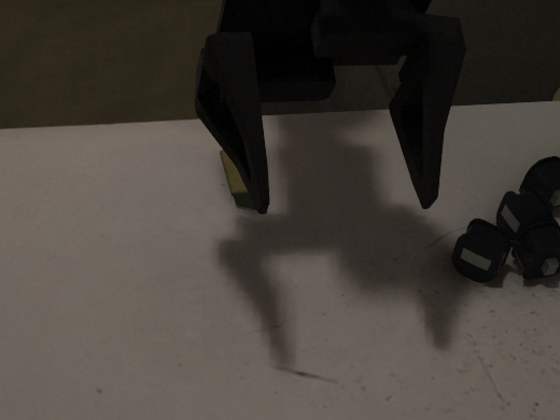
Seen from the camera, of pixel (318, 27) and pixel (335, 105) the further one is pixel (335, 105).
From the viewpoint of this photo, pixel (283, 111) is 50.0 inches away.
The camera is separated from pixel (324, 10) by 17.2 inches.
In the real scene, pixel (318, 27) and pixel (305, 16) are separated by 0.8 inches, point to point.
